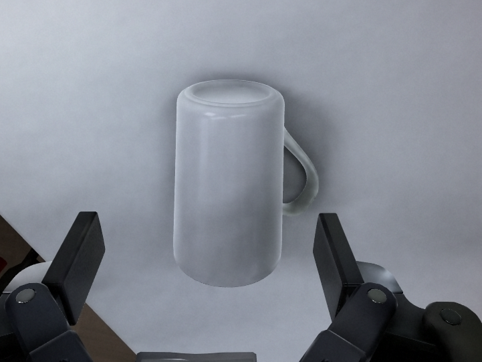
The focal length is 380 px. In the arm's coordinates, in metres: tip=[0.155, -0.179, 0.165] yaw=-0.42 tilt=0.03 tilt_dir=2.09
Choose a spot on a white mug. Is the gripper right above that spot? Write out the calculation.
White mug: at (236, 240)
Spot straight below the gripper: (216, 138)
Gap right in the image ~ 0.014 m
Gap up in the image ~ -0.070 m
Image right, in the arm's axes = (cos(yaw), sin(yaw)) = (cos(-0.42), sin(-0.42)) = (0.913, -0.408)
Image up, in the arm's axes = (-sin(yaw), cos(yaw)) = (0.408, 0.913)
Move = gap right * image right + gap up * image up = 0.014 * (0.913, -0.408) + (-0.070) * (0.408, 0.913) = (-0.016, -0.070) m
New position = tip + move = (0.155, -0.179) + (-0.016, -0.070) = (0.139, -0.249) m
Length of the move = sqrt((-0.016)**2 + (-0.070)**2) = 0.072 m
Lined up (within 0.02 m)? 0.072 >= 0.02, so no
